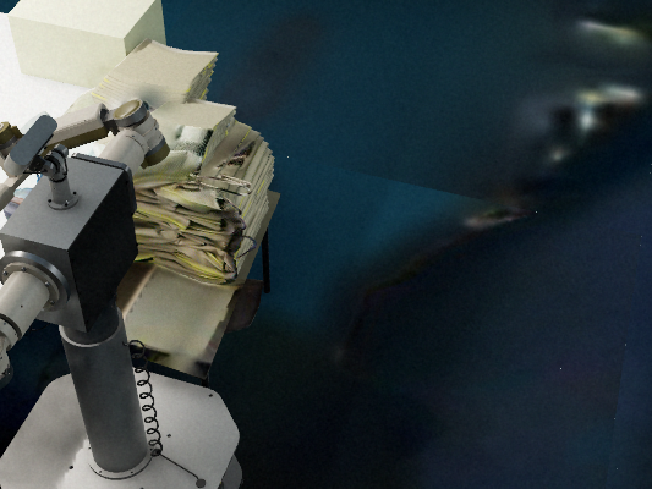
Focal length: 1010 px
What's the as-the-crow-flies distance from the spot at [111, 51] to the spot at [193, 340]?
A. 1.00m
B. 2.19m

A

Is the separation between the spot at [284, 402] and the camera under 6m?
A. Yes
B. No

A

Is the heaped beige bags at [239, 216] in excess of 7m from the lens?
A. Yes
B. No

B

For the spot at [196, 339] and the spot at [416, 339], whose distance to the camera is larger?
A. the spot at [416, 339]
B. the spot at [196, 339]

A

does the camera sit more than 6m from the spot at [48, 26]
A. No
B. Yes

A

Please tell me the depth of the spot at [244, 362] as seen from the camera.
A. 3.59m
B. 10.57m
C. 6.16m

A

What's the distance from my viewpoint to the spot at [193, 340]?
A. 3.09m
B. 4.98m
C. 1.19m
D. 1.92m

A

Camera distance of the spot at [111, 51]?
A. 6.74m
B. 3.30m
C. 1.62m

B

